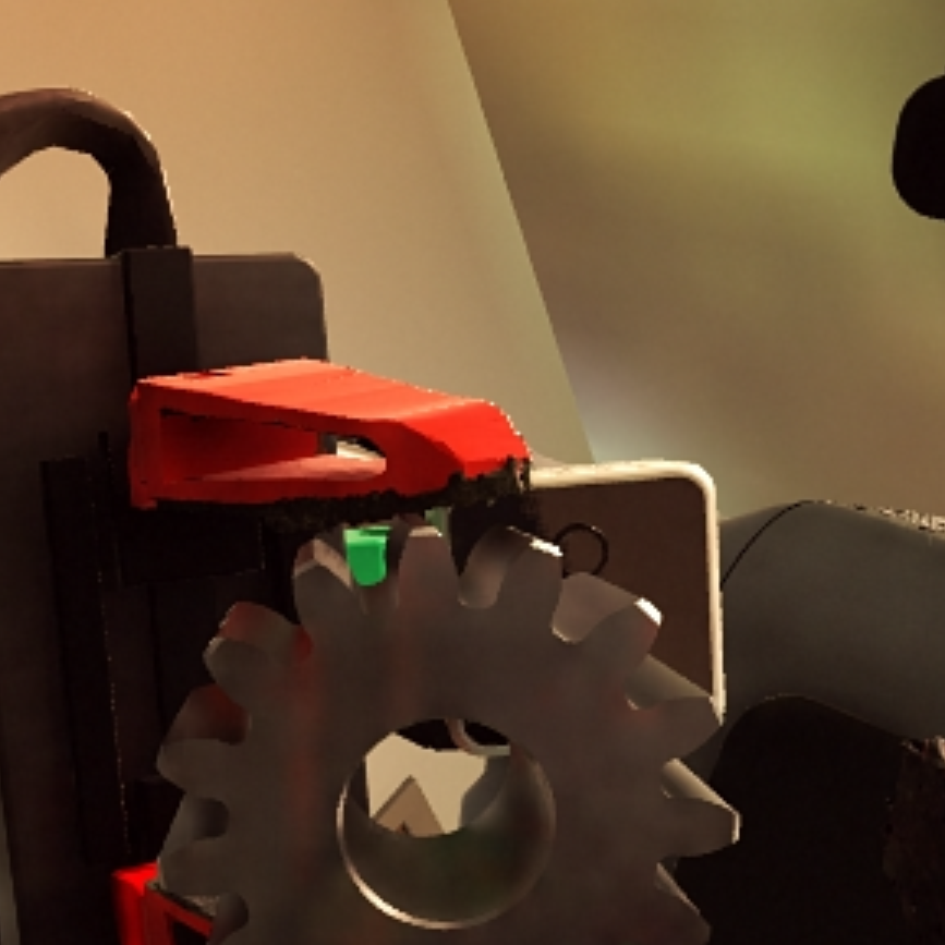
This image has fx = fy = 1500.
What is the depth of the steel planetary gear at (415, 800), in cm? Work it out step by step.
Actual size ≈ 4.4 cm
Opposite edges: (190, 696), (709, 937)
Size in pixels = √((709 − 190)² + (937 − 696)²) = 572 px
Depth = focal length × actual size ÷ size in pixels = 1500 × 4.4 ÷ 572 = 11.5 cm
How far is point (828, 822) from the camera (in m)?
0.41
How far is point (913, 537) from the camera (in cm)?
43.7
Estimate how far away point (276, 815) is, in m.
0.11
